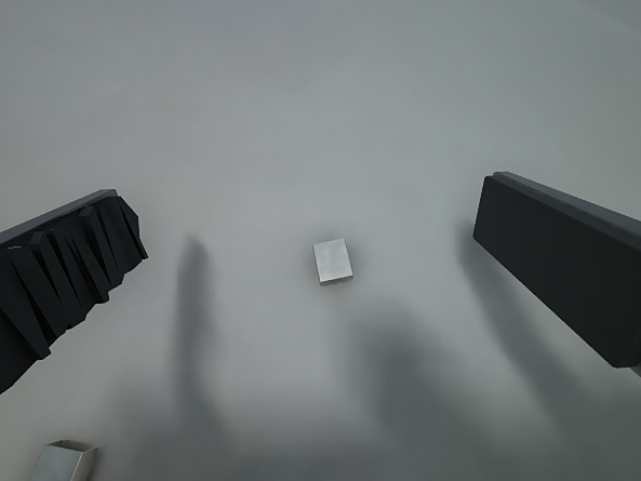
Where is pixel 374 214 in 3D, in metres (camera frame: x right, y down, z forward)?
(0.022, -0.010, 0.116)

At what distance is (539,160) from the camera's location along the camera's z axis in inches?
4.84

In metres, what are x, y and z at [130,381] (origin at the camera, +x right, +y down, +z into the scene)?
(-0.061, 0.045, 0.097)

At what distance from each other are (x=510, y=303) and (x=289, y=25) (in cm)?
17.6

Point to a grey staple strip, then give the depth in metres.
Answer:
[337, 266], 0.103 metres

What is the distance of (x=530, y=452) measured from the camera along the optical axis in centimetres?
8.5

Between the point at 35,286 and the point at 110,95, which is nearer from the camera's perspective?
the point at 35,286

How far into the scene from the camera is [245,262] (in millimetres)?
111

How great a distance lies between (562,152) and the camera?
12.4cm

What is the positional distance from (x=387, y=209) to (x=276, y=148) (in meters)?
0.06

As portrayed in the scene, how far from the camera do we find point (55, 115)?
143mm

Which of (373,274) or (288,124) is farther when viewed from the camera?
(288,124)

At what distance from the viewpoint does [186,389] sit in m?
0.10

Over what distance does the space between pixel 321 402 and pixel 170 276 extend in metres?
0.07

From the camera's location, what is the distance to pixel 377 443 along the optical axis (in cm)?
8.8

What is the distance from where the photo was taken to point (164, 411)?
0.307 feet

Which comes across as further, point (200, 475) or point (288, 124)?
point (288, 124)

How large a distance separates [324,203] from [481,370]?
3.15 inches
